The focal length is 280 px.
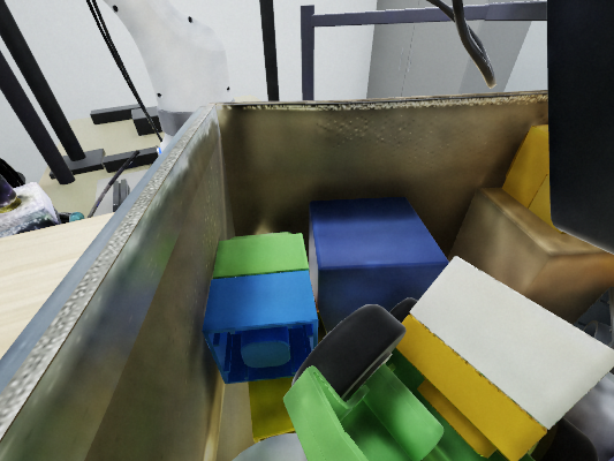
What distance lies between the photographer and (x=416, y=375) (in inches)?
2.90

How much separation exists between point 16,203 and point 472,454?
0.525 metres

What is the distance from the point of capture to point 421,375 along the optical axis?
0.073m

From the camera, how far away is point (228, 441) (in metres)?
0.108

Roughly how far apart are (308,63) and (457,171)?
66.3 cm

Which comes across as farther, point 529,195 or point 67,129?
point 67,129

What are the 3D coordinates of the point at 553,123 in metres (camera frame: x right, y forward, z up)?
(0.052, 0.065, 0.023)

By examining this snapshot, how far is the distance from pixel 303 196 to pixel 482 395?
108mm

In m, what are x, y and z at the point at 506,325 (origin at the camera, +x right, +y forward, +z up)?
(0.043, 0.064, -0.021)

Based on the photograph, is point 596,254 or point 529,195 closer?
point 596,254

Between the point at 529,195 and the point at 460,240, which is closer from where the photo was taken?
the point at 529,195

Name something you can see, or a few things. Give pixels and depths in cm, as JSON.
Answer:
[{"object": "white toy brick", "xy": [517, 394], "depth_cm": 6.0}]

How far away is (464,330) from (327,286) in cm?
5.5

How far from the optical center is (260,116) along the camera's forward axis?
0.395 ft

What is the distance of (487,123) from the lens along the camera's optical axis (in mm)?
134

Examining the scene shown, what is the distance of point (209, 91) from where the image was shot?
371mm

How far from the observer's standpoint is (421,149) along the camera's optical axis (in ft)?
0.454

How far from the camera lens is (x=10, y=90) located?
0.465 metres
